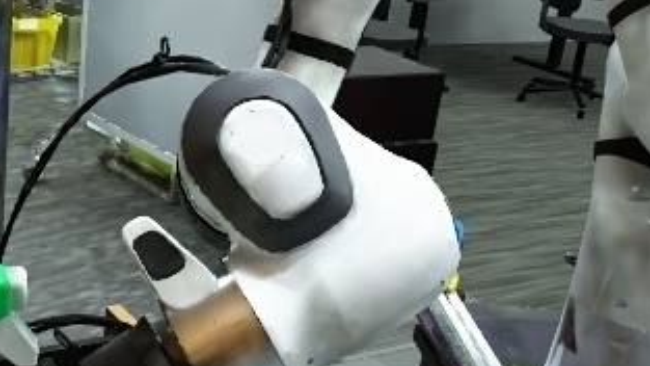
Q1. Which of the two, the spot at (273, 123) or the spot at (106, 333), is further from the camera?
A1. the spot at (106, 333)

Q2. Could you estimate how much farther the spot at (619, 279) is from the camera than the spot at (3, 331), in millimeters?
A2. 365 mm

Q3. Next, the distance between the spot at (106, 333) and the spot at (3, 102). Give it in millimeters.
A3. 334 mm

